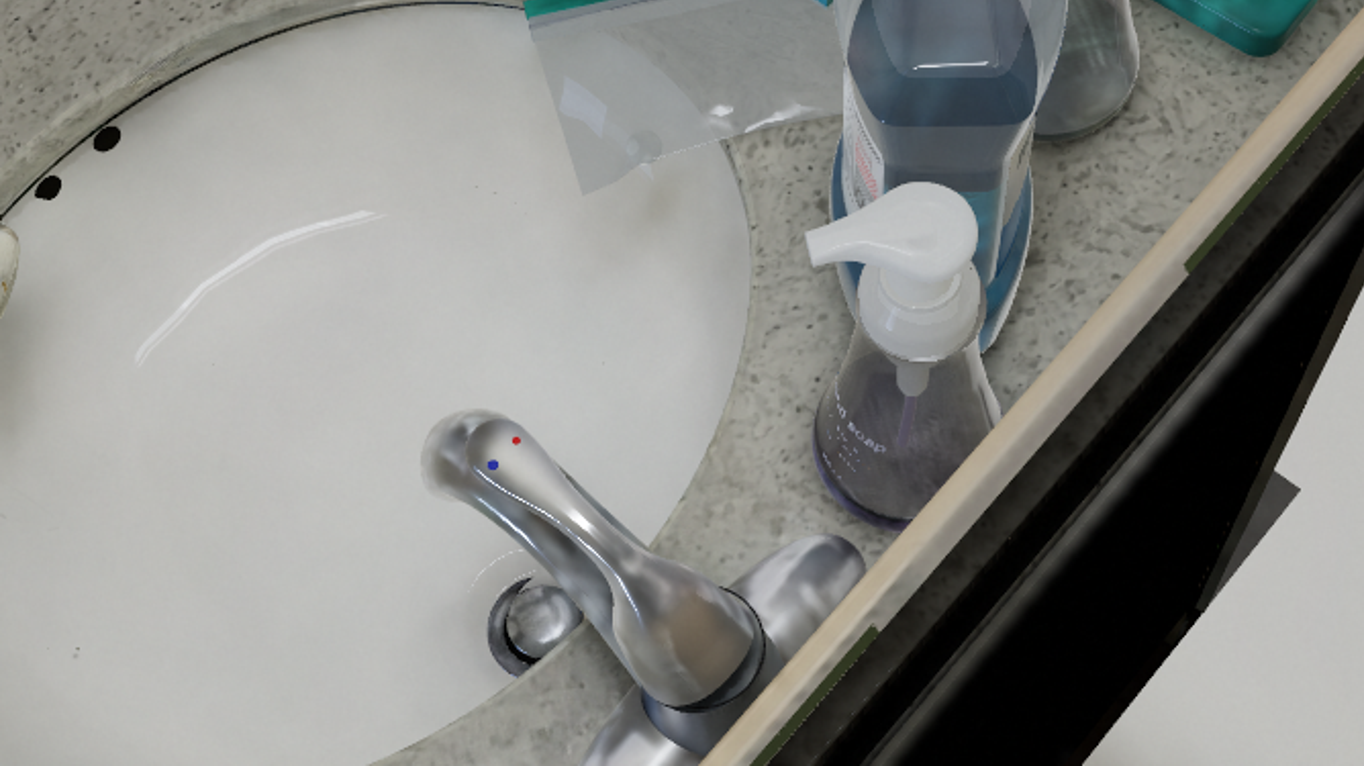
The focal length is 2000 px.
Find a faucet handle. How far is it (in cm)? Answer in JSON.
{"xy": [689, 632], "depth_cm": 69.8}
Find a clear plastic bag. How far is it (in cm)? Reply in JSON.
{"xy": [778, 50], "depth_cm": 91.9}
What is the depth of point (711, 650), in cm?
70.7
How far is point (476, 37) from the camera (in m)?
0.993
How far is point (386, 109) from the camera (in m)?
1.014
